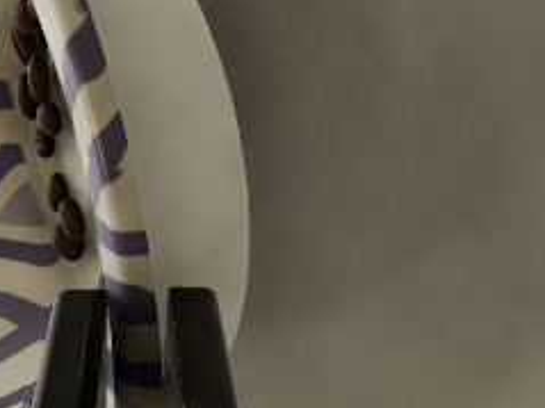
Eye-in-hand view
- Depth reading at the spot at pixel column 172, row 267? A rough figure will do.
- 15 cm
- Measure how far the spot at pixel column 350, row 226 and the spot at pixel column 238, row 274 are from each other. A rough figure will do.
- 3 cm
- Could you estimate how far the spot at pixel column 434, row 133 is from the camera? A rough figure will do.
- 17 cm
